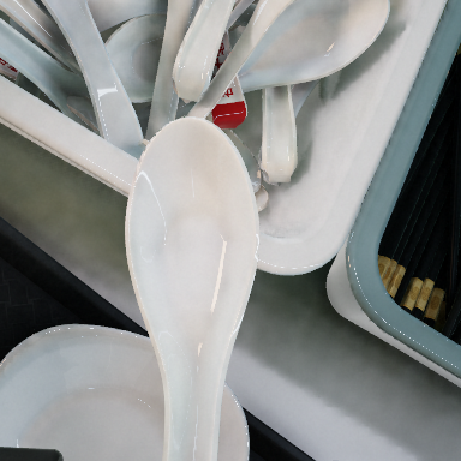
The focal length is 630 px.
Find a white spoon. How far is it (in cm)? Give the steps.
Position in the image: (185, 255)
Endpoints: (133, 288), (250, 288)
Size in the image = 250 - 133 = 117 px
Physical size ≈ 3.4 cm
Distance = focal length · physical size / size in the image = 630 · 3.4 / 117 = 18.3 cm
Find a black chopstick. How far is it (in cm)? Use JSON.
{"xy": [455, 192], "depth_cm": 37.8}
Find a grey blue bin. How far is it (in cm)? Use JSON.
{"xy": [370, 312], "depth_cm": 25.5}
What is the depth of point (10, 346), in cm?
29.9
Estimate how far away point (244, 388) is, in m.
0.331
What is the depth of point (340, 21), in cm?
30.8
